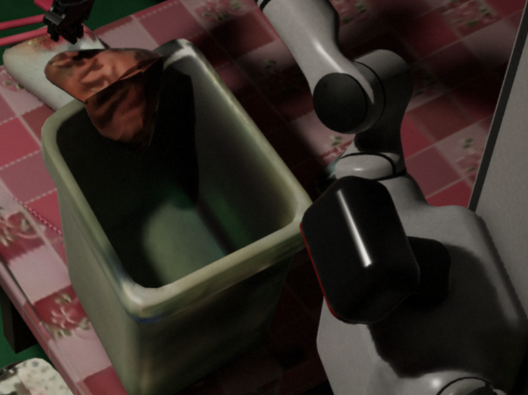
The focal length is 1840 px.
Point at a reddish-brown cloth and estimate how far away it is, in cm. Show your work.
Position in the image: (88, 78)
Edges: (60, 88), (158, 104)
Apparent size = √((158 − 60)² + (104 − 88)²) = 99 px
Actual size ≈ 13.8 cm
Distance from the camera = focal length × actual size / apparent size = 1840 × 13.8 / 99 = 256.5 cm
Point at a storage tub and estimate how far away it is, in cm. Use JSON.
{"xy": [157, 266], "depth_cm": 259.9}
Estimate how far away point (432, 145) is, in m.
2.779
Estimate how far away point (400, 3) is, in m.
2.952
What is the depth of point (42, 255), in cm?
260.4
